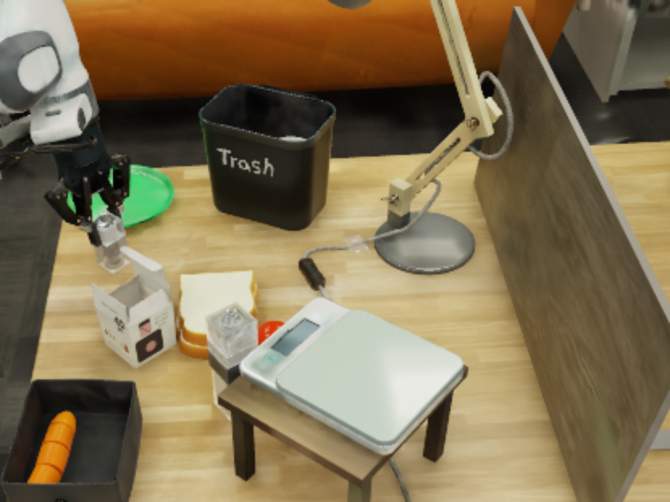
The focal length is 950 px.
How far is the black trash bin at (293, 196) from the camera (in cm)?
143.2
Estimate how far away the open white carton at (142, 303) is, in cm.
128.3
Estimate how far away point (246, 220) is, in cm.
151.3
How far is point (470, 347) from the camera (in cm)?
128.1
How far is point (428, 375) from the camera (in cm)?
101.0
